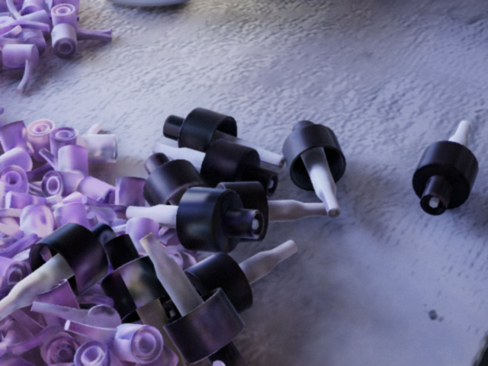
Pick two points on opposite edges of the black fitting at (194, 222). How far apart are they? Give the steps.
True span ≈ 3.0 cm
Endpoints: (192, 250), (197, 186)
Span in the image = √((197 − 192)² + (250 − 186)²) = 64 px
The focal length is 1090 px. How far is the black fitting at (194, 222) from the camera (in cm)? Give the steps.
Depth = focal length × true span / span in the image = 1090 × 3.0 / 64 = 51.1 cm
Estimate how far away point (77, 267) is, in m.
0.478
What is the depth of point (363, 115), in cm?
63.9
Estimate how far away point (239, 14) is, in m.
0.737
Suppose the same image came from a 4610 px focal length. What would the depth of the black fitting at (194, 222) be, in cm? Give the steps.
Depth = focal length × true span / span in the image = 4610 × 3.0 / 64 = 216.1 cm
